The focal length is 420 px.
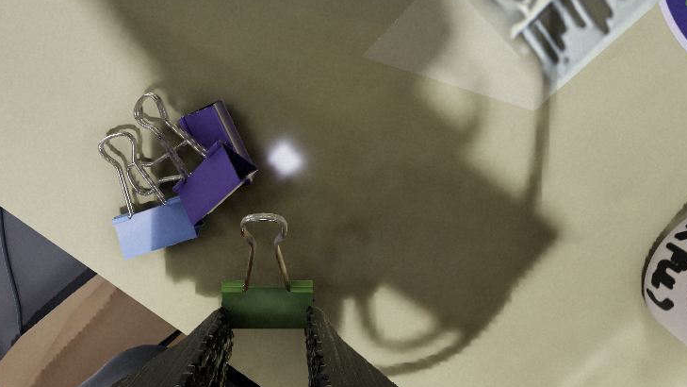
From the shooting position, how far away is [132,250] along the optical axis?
160 millimetres

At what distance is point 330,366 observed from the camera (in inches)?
4.28

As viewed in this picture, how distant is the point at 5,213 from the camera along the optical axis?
1.488 feet

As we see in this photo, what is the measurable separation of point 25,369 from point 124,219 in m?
0.495

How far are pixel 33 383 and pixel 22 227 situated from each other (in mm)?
198

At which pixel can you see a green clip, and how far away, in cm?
(281,315), 15.0 cm

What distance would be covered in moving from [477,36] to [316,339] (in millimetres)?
117

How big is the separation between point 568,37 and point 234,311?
155 millimetres

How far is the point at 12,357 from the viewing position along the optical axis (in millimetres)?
478

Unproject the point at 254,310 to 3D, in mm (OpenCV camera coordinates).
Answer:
(-32, 41, 148)

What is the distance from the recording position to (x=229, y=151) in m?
0.144

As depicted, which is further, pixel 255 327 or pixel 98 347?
pixel 98 347

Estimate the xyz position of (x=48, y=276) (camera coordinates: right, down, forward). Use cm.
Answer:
(-37.2, 10.4, 48.9)

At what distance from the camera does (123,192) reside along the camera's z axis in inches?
6.08

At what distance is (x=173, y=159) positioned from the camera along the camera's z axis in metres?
0.149

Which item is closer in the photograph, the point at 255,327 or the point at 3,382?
the point at 255,327

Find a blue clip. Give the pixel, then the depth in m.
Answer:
(139, 241), 0.160 m

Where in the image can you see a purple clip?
(214, 169)

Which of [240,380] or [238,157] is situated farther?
[240,380]

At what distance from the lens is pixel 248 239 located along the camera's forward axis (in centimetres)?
13.0
